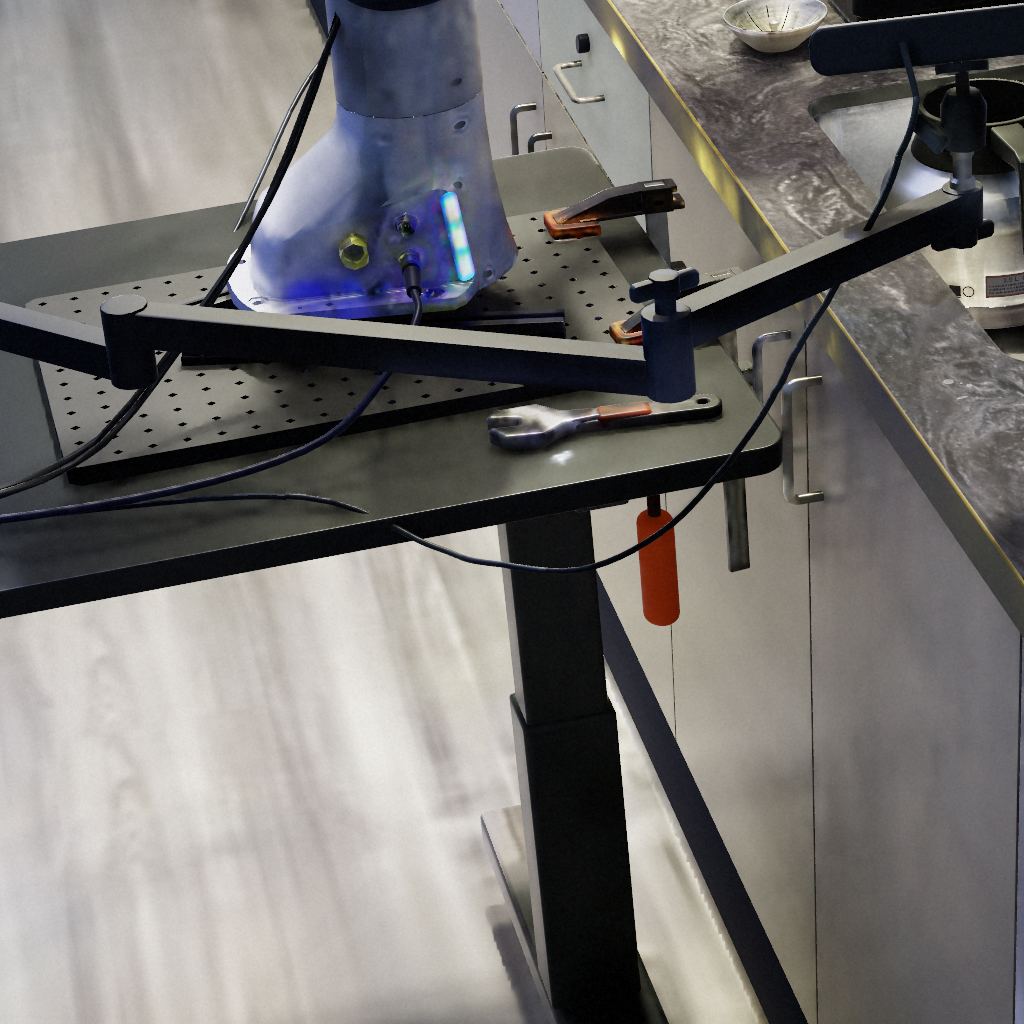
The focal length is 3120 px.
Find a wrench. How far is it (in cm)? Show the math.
Position in the image: (523, 433)
Endpoints: (488, 429), (721, 411)
Apparent size = √((721 - 488)² + (429 - 411)²) = 234 px
Real size ≈ 16.8 cm
Distance = focal length · real size / apparent size = 3120 · 16.8 / 234 = 224.0 cm
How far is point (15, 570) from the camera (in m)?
2.136
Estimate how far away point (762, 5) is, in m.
2.659
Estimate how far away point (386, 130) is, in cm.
229.7
